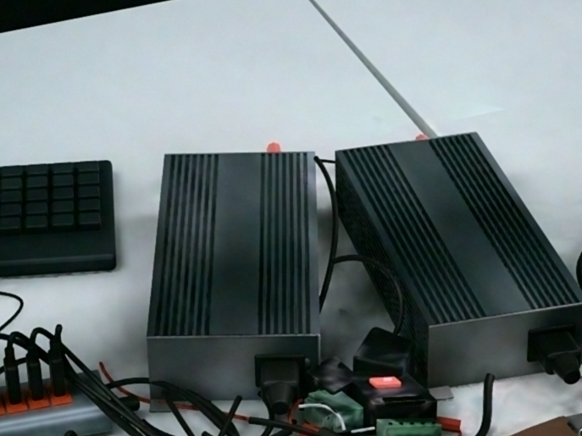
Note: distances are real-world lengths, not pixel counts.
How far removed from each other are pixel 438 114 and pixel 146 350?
388 mm

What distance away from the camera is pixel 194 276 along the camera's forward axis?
1.38 metres

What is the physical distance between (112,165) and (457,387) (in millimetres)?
368

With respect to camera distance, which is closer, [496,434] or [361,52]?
[496,434]

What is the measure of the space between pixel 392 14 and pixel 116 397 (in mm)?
626

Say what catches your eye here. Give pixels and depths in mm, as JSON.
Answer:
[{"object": "small black adapter", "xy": [386, 389], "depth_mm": 1304}, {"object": "keyboard", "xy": [10, 240], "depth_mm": 1488}]

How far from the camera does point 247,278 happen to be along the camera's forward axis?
137.3 cm

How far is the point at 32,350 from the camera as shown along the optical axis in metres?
1.29

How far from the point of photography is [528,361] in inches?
53.26

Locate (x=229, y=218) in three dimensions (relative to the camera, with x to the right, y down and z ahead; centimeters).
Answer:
(-4.2, 0.1, 143.8)

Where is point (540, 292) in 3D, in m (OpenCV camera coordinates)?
(0.161, 0.048, 1.355)

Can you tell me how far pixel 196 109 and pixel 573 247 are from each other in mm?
352

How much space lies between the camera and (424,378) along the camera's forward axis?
135.1cm

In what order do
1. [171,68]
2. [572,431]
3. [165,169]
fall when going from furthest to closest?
[171,68] > [165,169] > [572,431]

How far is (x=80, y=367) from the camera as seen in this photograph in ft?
4.31

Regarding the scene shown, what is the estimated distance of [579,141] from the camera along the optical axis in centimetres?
162.7

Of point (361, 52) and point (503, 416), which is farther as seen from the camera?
point (361, 52)

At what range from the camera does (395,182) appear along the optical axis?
4.846 feet
